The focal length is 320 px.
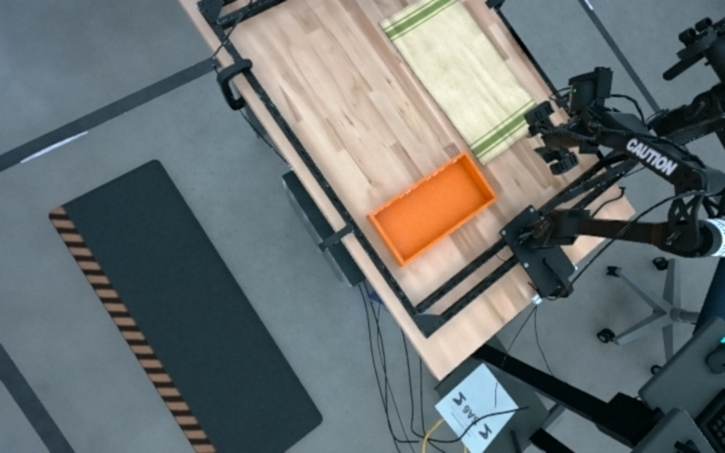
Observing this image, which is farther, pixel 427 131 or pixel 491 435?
pixel 491 435

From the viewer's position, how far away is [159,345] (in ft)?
4.625

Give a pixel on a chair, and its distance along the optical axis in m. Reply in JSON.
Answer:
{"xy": [714, 309], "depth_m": 1.285}

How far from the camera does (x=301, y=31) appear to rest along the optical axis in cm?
83.4

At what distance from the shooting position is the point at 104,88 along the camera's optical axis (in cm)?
151.9

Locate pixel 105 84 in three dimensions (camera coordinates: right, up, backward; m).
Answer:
(-1.238, 0.686, -1.523)

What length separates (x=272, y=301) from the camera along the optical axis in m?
1.526

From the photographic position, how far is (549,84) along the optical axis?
37.53 inches

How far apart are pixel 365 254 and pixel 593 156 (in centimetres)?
75.0

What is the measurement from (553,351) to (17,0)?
3231mm

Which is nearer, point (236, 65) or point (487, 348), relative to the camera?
point (236, 65)

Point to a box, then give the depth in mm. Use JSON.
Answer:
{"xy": [445, 199], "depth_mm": 838}

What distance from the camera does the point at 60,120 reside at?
146.9 centimetres

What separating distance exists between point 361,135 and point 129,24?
62.40 inches

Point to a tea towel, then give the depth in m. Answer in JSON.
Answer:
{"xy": [472, 63], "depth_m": 0.905}

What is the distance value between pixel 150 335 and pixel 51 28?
153.8cm

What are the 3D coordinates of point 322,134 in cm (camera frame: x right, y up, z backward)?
(-10.3, 23.6, -80.8)

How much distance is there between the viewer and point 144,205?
1.474 m

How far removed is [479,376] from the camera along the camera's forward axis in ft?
5.078
